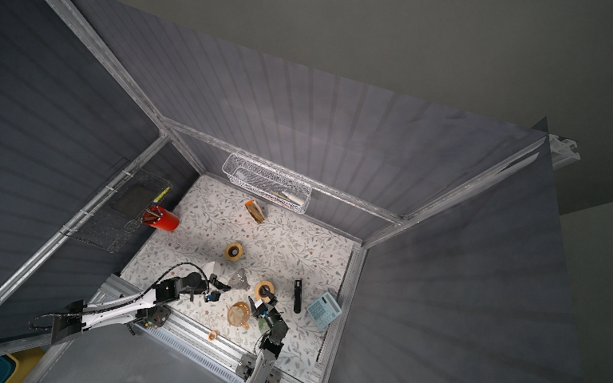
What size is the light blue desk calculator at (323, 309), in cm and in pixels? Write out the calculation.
True size ≈ 14.8 cm
Opposite edges: (312, 320), (335, 300)
Size in the image = √((335 - 312)² + (320 - 300)²) = 30 px
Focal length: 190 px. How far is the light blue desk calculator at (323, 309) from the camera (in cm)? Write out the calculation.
Depth = focal length · true size / size in the image = 190 · 14.8 / 30 = 93.7 cm
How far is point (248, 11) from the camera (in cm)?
140.3
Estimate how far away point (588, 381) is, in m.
0.31
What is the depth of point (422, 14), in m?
1.04
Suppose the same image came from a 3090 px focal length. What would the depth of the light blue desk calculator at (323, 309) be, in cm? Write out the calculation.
Depth = focal length · true size / size in the image = 3090 · 14.8 / 30 = 1524.4 cm
